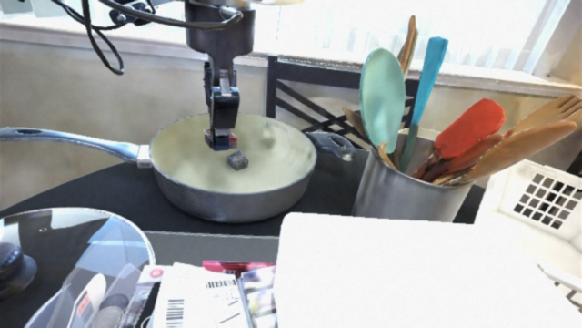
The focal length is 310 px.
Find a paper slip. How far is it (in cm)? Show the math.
Pixel: (225, 300)
Opposite edges: (208, 303), (239, 295)
Size in pixels = √((239 - 208)² + (303 - 295)²) = 32 px
Real size ≈ 2.1 cm
Depth = focal length · real size / size in pixels = 310 · 2.1 / 32 = 20.3 cm
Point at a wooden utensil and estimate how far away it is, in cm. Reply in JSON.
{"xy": [505, 151], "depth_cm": 26.2}
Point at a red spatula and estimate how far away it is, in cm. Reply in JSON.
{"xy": [450, 143], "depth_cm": 40.5}
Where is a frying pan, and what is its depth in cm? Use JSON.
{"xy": [285, 179], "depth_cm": 57.1}
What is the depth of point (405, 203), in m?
0.357
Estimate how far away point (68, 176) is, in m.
1.051
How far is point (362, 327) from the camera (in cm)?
17.2
